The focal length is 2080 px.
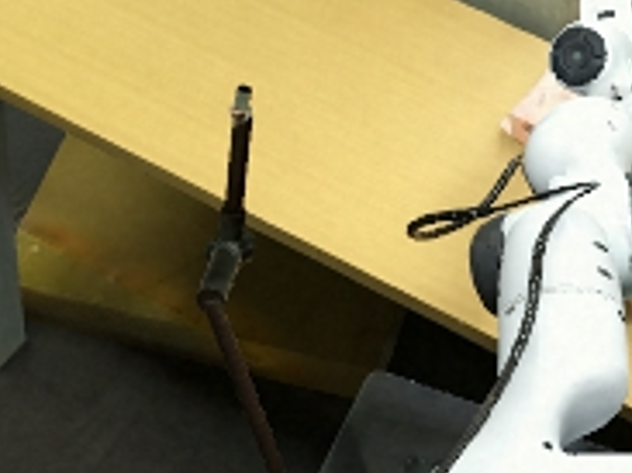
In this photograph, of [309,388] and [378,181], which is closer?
[378,181]

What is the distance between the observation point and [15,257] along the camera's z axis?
3.193 m

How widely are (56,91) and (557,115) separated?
87.6 cm

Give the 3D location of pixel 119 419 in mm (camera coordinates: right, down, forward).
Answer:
(-300, 280, 3246)

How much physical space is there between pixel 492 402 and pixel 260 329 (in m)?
1.578

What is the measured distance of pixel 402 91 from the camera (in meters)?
2.658

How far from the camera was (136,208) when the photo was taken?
338.9 centimetres

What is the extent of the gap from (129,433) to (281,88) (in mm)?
787

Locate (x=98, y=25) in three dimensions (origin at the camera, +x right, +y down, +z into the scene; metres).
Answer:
(-0.282, -0.274, 2.728)

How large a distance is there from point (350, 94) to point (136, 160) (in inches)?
11.17

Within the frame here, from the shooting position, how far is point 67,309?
3.305 m

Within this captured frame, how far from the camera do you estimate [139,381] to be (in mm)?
3290

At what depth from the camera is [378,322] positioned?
324.8cm

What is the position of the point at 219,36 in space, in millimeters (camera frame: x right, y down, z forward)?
(-126, -261, 2718)

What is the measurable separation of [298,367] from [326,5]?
707 mm

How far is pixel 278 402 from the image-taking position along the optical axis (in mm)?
3264

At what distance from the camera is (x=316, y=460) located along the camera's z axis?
10.491 ft

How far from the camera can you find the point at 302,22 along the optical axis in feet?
8.970

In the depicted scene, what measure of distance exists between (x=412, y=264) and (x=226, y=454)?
819mm
